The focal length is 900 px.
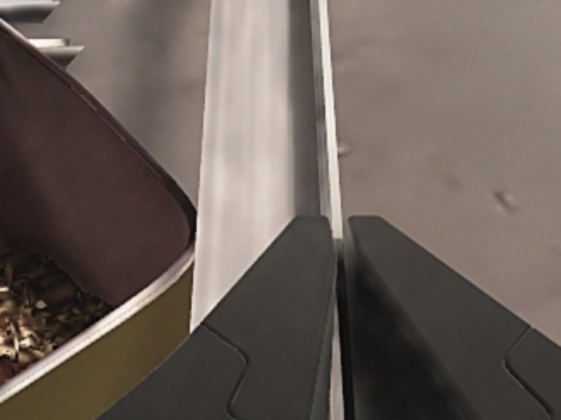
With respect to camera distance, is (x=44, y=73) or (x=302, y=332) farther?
(x=44, y=73)

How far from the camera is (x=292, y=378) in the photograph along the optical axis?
67mm

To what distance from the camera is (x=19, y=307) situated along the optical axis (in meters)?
0.28

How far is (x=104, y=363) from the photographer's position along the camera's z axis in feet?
0.57

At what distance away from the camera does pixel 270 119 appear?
0.15 meters

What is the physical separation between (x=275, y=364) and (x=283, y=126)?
0.08 meters

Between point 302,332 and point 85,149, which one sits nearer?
point 302,332

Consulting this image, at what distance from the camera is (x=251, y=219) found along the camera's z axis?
0.435ft

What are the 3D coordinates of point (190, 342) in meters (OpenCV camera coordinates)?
(-0.007, 0.011, 0.072)

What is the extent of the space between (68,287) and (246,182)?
0.17m

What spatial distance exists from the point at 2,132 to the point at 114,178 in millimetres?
62

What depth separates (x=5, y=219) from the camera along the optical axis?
0.961 feet

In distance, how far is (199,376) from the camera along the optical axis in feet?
0.22

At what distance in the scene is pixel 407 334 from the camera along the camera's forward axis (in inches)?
3.01

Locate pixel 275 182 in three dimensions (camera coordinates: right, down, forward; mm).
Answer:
(-1, -4, 138)

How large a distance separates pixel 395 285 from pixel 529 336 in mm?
15

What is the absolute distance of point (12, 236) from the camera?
300 mm

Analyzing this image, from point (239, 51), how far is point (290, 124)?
0.02 metres

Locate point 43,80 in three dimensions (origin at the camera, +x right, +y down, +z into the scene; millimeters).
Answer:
(-58, -32, 219)
